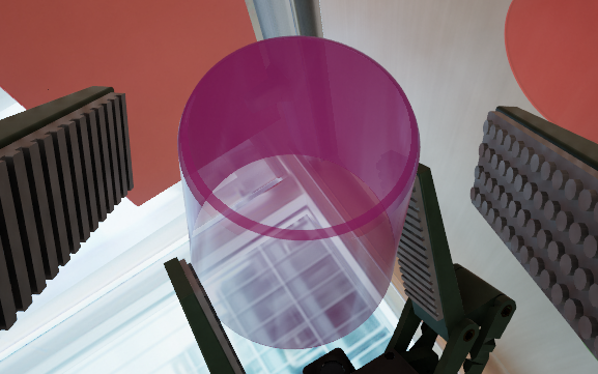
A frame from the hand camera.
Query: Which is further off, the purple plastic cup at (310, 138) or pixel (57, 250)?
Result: purple plastic cup at (310, 138)
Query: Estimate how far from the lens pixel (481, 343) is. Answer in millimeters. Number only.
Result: 204
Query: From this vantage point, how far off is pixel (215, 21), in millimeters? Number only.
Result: 670
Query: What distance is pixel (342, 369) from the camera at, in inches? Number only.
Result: 9.5
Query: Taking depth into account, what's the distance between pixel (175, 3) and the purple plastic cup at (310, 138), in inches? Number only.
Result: 22.3
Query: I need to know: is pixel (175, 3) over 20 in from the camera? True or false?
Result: True.
